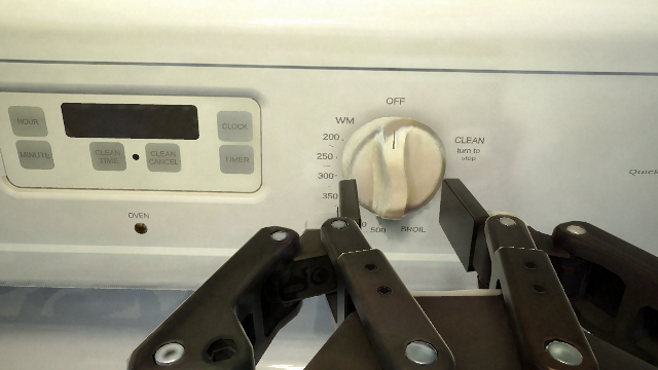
What offset, measured in the gripper's frame, separates the fingertips from the spot at pixel (42,131)?
left: 0.182 meters, up: 0.015 meters and forward: 0.051 meters
how much do we translate the arm in the plane normal to the approach direction to target the spot at pixel (45,366)
left: 0.257 meters and down: 0.188 meters
Pick whichever of the oven dial at (408,179) and the spot at pixel (549,9) is closer to the fingertips.
the oven dial at (408,179)
How far should I advance the hand so its fingertips are level with the spot at pixel (45,366)?
0.080 meters
